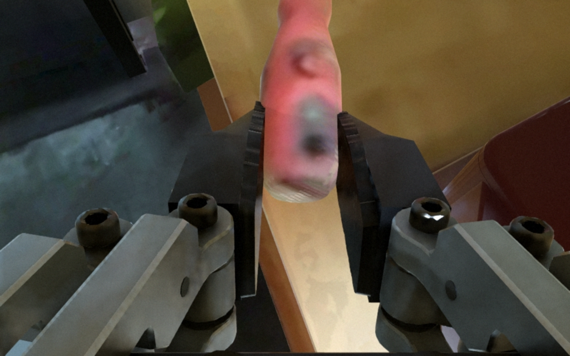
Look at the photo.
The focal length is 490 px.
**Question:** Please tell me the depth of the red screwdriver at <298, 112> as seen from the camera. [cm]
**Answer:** 11.5

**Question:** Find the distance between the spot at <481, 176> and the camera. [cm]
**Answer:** 17.0

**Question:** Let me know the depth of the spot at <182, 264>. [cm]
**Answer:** 5.8

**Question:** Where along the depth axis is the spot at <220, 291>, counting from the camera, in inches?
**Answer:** 2.9

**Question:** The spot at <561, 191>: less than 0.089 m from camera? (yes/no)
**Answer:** no

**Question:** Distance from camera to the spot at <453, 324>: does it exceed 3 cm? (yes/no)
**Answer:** yes

